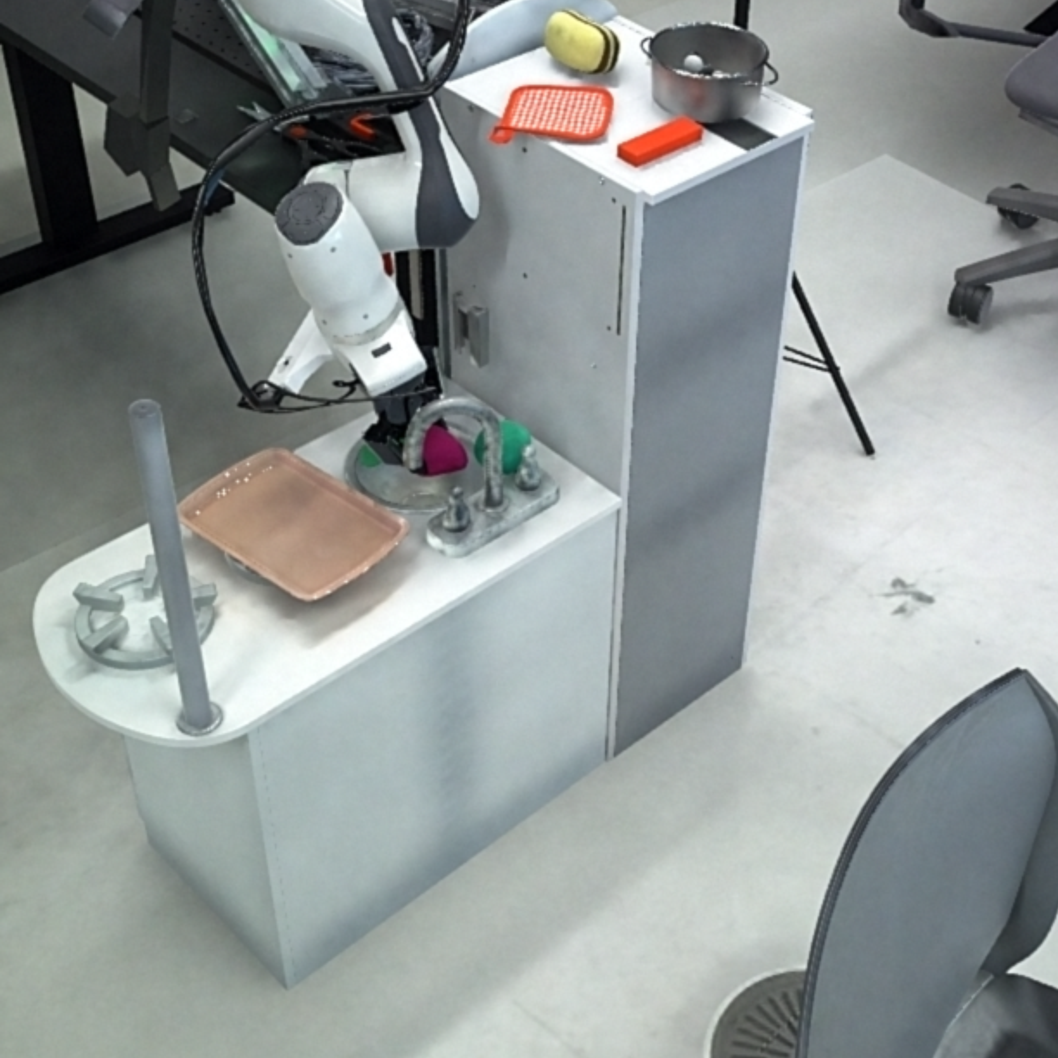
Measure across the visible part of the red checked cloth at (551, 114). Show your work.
Physical size ~ 10.8 cm
Edge pixels: (503, 114), (611, 114)
Size in the image = 611 - 503 = 108 px
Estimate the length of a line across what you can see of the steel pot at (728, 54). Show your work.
Physical size ~ 12.1 cm
Edge pixels: (651, 85), (769, 57)
Size in the image = sqrt((769 - 651)**2 + (85 - 57)**2) = 121 px
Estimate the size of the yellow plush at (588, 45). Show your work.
Physical size ~ 8.4 cm
Edge pixels: (547, 25), (617, 60)
Size in the image = sqrt((617 - 547)**2 + (60 - 25)**2) = 78 px
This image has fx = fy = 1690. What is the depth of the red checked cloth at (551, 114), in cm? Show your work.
Depth = focal length * physical size / size in the image = 1690 * 10.8 / 108 = 169.0 cm
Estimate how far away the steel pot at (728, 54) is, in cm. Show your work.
Depth = focal length * physical size / size in the image = 1690 * 12.1 / 121 = 169.0 cm
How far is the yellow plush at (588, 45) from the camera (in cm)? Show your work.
Depth = focal length * physical size / size in the image = 1690 * 8.4 / 78 = 182.0 cm
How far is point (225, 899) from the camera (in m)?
1.875
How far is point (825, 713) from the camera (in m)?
2.211
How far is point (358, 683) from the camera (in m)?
1.672
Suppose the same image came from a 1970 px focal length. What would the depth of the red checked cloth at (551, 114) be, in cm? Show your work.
Depth = focal length * physical size / size in the image = 1970 * 10.8 / 108 = 197.0 cm
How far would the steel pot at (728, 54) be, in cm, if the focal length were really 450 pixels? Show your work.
Depth = focal length * physical size / size in the image = 450 * 12.1 / 121 = 45.0 cm
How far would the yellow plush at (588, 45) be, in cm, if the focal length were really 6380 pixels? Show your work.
Depth = focal length * physical size / size in the image = 6380 * 8.4 / 78 = 687.1 cm
